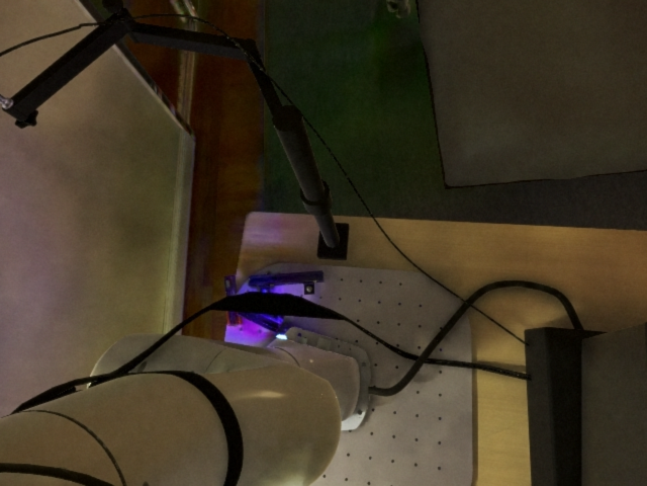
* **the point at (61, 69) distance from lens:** 58.3cm
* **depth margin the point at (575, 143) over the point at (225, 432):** 86.8cm
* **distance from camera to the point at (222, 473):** 24.8cm
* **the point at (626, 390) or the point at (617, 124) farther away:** the point at (617, 124)
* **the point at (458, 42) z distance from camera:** 123.5cm
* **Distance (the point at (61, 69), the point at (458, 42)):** 116.6cm
